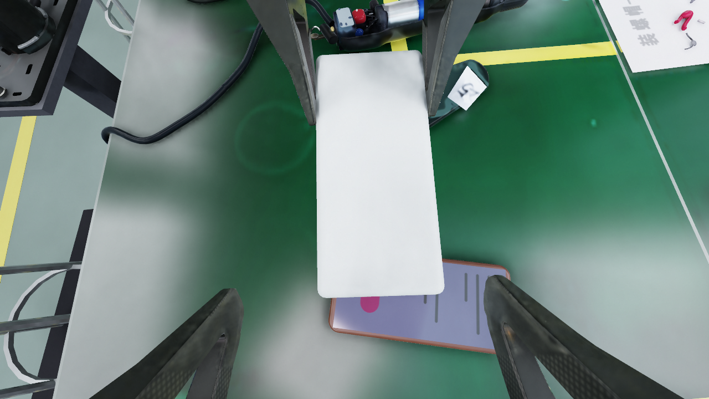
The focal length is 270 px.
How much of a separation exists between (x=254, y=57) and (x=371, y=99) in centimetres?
24.2

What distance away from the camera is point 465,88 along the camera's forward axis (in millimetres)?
297

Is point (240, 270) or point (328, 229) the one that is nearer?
point (328, 229)

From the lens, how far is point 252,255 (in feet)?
0.857

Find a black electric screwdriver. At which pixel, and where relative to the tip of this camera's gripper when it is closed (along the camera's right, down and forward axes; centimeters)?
(397, 27), offset (4.6, -22.6, 19.7)

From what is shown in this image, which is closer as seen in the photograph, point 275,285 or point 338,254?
point 338,254

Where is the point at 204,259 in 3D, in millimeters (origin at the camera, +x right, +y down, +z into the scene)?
(-146, 59, 262)

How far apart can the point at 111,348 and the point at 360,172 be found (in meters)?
0.280

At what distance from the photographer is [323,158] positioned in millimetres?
159

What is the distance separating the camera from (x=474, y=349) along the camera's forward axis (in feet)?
0.735

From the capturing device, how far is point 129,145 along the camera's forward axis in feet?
0.987

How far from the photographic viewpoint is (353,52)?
0.330 m

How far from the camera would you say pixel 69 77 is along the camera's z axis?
1.256ft

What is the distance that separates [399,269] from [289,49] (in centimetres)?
12.8

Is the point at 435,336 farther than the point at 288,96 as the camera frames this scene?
No

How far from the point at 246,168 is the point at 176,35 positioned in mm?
218

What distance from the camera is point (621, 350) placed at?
0.229m

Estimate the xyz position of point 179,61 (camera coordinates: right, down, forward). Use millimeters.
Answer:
(-218, -171, 333)
